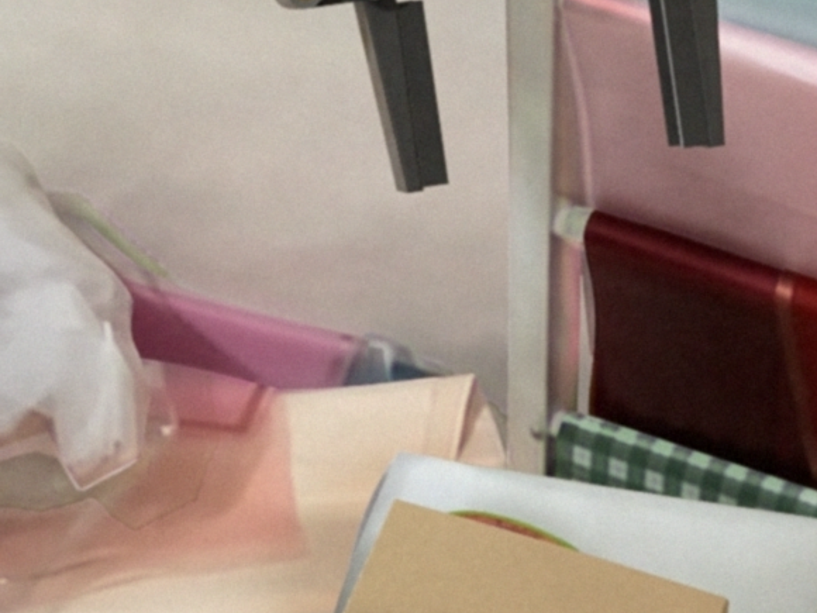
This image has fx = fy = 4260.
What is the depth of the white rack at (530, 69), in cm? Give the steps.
Actual size ~ 3.3 cm
Edge pixels: (508, 188), (578, 188)
Apparent size = 578 - 508 = 70 px
Distance from the camera = focal length * actual size / apparent size = 4260 * 3.3 / 70 = 200.8 cm
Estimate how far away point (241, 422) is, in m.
2.205
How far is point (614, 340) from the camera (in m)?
2.041
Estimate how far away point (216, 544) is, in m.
2.105
